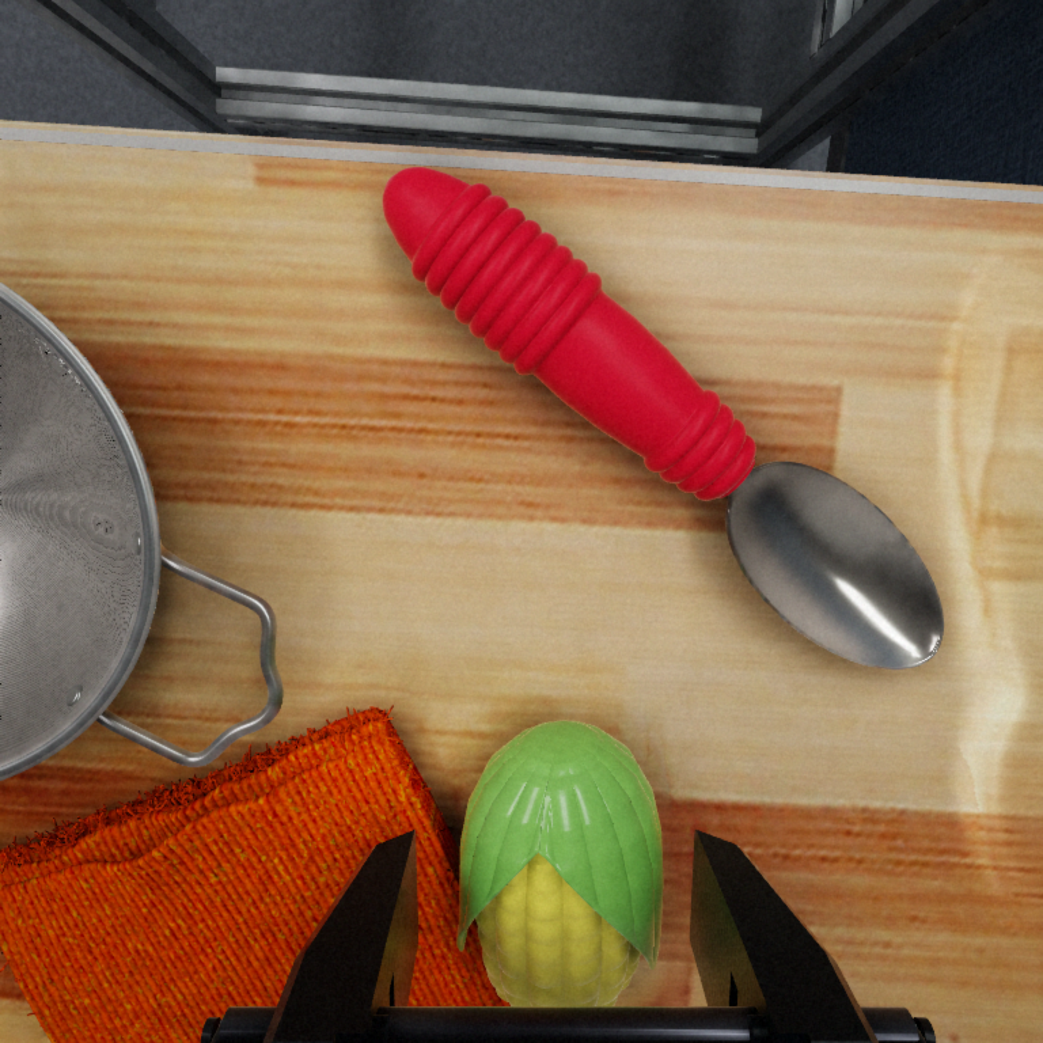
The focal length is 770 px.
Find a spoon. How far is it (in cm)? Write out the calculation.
Position in the image: (814, 575)
Edges: (402, 169), (932, 657)
Apparent size = √((932 - 402)² + (657 - 169)²) = 720 px
Actual size ≈ 14.2 cm
Distance from the camera = focal length · actual size / apparent size = 770 · 14.2 / 720 = 15.2 cm
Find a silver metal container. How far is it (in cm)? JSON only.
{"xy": [78, 463], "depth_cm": 15.3}
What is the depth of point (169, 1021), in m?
0.177
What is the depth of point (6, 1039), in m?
0.192
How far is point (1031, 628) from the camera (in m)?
0.169
